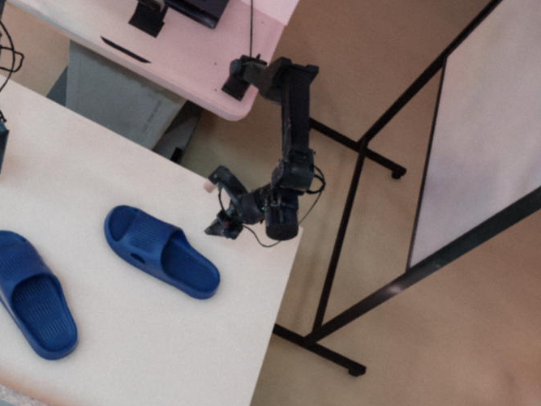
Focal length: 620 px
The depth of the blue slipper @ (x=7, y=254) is 1.13 m.
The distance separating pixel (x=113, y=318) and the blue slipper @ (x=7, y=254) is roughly 0.24 m.
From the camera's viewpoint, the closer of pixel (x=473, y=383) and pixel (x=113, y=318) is pixel (x=113, y=318).
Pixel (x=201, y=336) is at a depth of 1.27 m.
